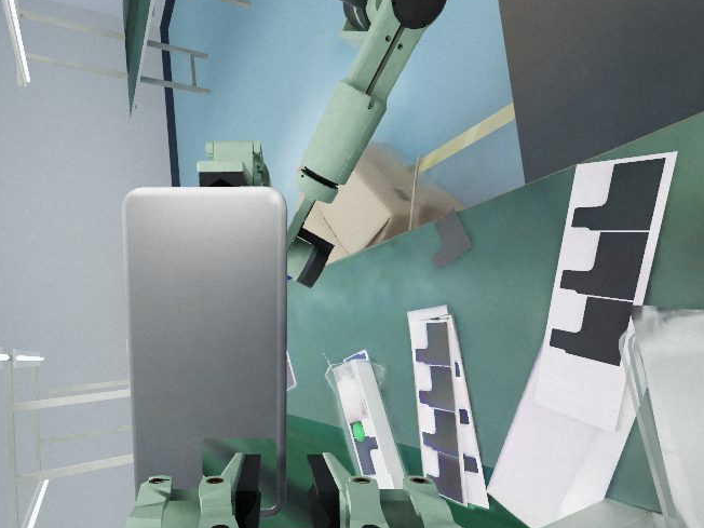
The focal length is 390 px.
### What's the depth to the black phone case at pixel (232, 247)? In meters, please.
0.185

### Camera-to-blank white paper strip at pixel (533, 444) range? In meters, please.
0.509

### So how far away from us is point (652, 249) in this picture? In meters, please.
0.441

